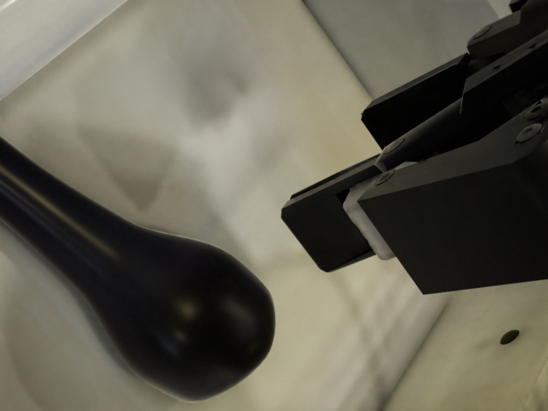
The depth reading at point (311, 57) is 0.522 m.
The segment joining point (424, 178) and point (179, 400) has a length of 0.194 m.
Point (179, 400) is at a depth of 0.420 m.
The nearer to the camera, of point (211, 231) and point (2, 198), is point (2, 198).
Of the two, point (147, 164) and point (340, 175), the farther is point (147, 164).
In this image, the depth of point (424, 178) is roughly 0.250 m.
